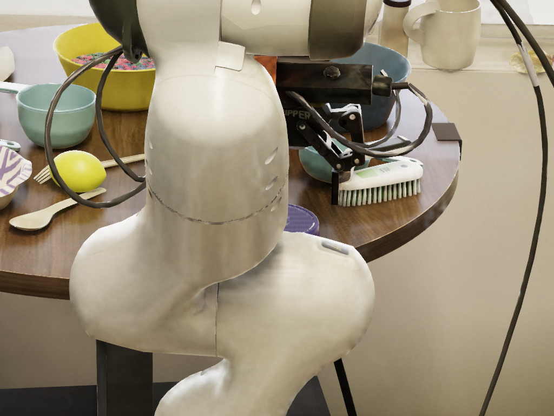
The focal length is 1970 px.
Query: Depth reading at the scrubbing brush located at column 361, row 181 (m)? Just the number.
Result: 2.14
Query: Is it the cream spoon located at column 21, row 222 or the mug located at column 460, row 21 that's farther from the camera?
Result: mug
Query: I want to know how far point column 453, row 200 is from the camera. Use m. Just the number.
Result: 3.16
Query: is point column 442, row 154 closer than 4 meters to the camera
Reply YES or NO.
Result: YES
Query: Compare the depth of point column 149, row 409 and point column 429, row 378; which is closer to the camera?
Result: point column 149, row 409
